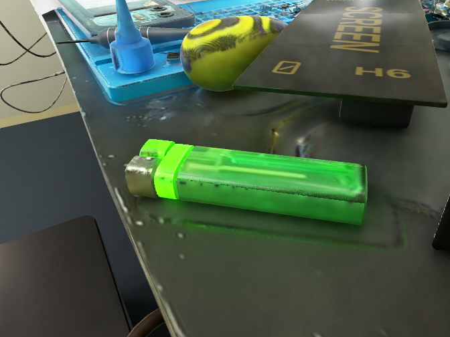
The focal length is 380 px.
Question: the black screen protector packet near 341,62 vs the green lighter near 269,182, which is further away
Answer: black screen protector packet

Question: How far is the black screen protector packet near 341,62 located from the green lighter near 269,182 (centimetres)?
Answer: 6.4

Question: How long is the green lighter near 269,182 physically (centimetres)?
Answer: 8.2

